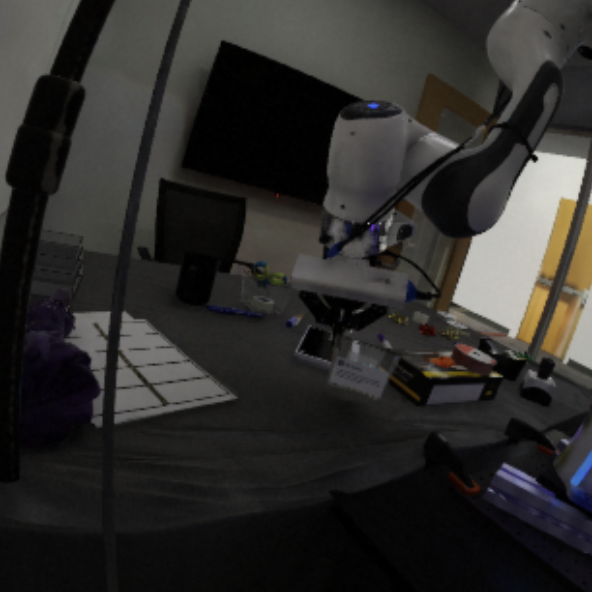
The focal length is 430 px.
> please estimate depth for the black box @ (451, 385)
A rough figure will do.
30 inches
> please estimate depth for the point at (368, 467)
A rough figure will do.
19 inches
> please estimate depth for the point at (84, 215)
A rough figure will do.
83 inches
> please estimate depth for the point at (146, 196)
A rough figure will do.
88 inches
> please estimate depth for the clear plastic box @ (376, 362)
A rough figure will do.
24 inches
